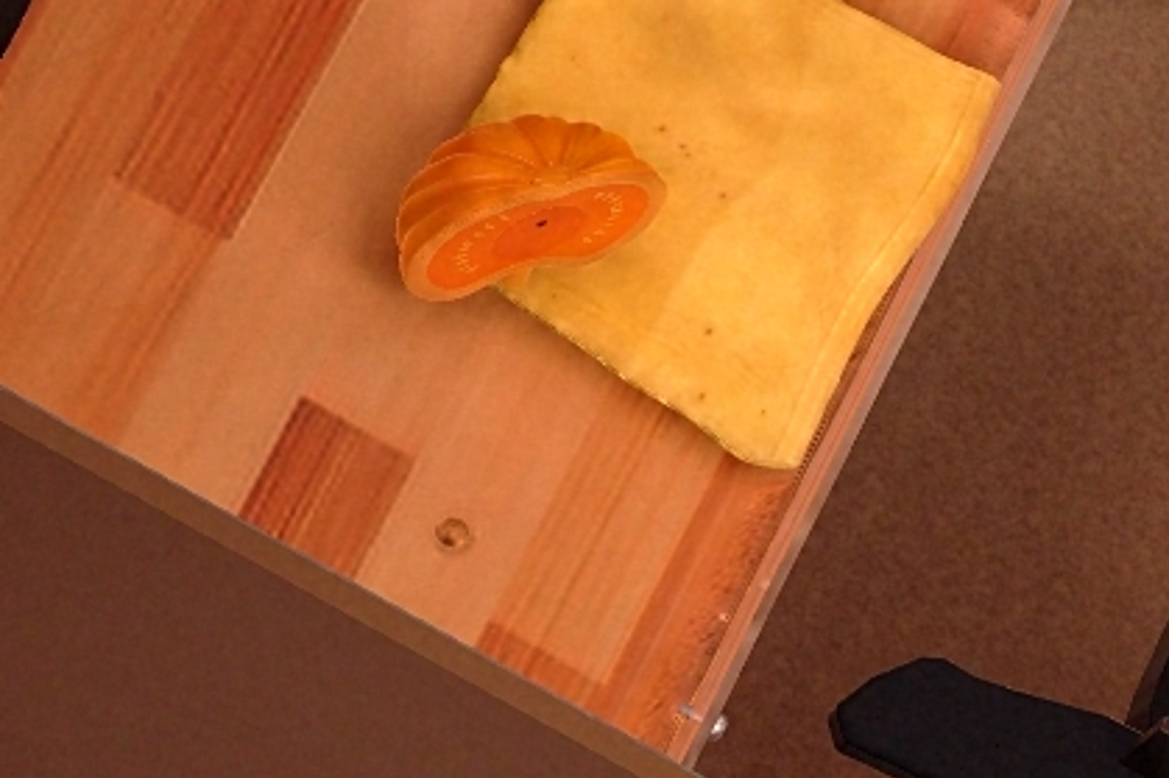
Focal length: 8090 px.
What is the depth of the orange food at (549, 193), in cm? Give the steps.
True size ~ 5.8 cm
Opposite edges: (396, 227), (655, 171)
Size in pixels = sqrt((655 - 396)**2 + (227 - 171)**2) = 265 px
Depth = focal length * true size / size in pixels = 8090 * 5.8 / 265 = 177.1 cm
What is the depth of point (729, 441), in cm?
180.8
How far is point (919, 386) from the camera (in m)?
2.39
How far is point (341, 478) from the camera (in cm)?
178.6
